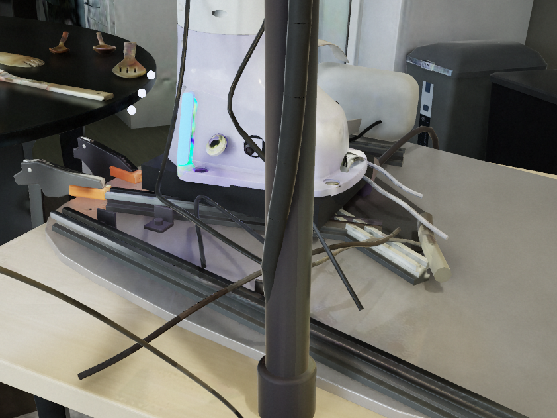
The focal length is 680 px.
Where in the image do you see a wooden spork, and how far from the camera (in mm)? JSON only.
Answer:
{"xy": [15, 61], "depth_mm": 1216}

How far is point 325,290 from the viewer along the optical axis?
594 mm

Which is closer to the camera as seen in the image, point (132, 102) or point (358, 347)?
point (358, 347)

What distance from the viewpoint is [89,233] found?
63.3 cm

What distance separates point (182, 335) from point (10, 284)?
0.17 metres

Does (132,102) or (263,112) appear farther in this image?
(132,102)

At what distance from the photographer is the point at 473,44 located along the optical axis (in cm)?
233.1

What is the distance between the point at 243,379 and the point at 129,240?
19.4 centimetres

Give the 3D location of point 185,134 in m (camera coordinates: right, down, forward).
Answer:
(-0.093, -0.074, 0.687)

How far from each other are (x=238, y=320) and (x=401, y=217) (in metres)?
0.28

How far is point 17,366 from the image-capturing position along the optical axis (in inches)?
19.54

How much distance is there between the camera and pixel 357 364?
0.48 metres

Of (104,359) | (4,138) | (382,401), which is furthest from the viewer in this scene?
(4,138)

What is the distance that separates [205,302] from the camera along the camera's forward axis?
496 millimetres

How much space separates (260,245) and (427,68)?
1764 mm

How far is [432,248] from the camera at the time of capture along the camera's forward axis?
61.6cm

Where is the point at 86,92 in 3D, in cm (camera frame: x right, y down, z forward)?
(-29.1, -17.7, 104.9)

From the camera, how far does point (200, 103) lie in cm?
67.9
